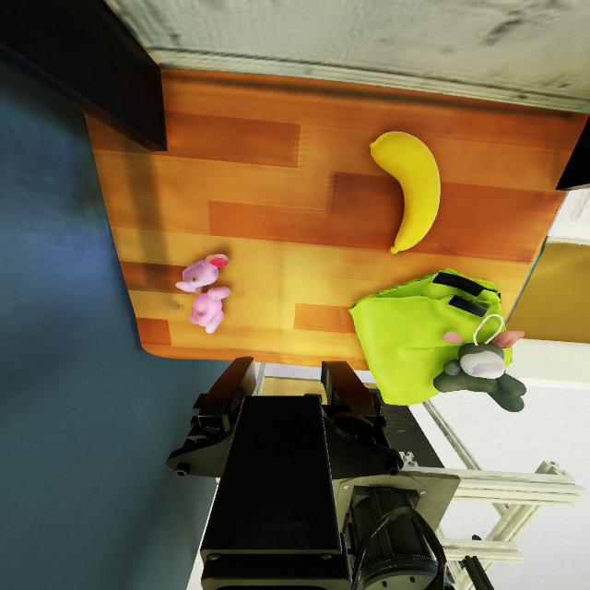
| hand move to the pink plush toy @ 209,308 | 74 millimeters left / 24 millimeters up / 47 millimeters forward |
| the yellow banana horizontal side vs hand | Right |
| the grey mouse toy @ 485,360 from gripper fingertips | 172 millimeters |
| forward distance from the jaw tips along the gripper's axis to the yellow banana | 44 millimeters |
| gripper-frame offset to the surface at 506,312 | 220 millimeters right / 11 millimeters up / 67 millimeters forward |
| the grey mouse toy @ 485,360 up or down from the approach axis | Down |
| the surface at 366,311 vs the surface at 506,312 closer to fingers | The surface at 366,311 |
